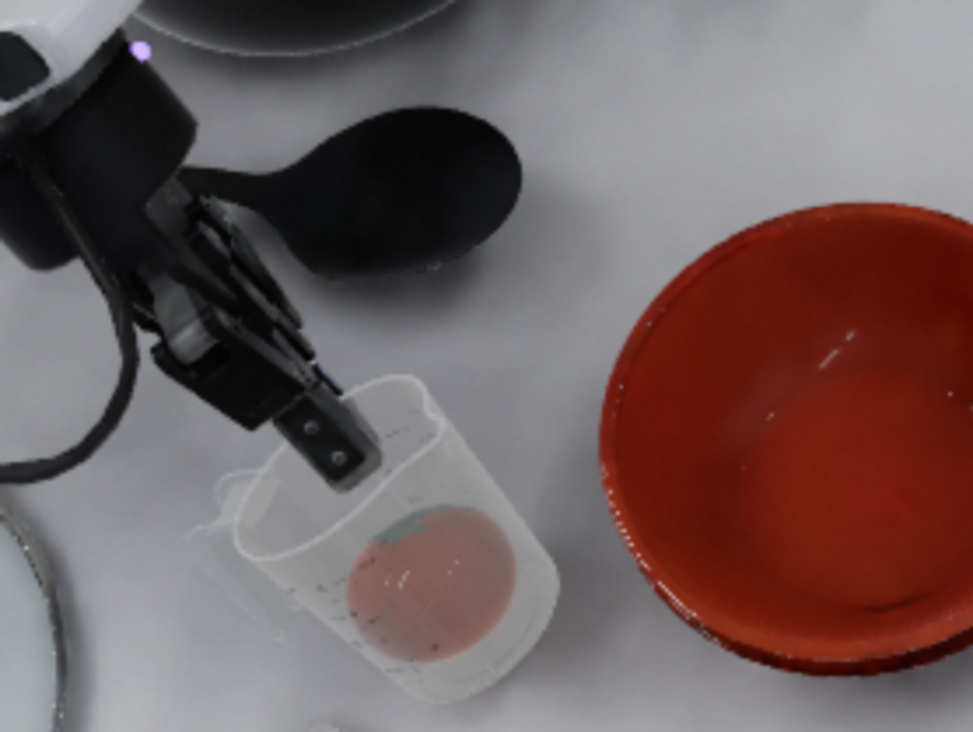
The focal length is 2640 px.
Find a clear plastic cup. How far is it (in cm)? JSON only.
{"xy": [411, 597], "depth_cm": 85.0}
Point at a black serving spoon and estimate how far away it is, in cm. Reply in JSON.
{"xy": [379, 187], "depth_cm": 102.5}
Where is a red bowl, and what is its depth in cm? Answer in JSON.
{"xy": [939, 418], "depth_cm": 89.6}
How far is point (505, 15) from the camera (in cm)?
105.7
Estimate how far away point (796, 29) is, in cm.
101.5
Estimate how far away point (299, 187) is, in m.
1.02
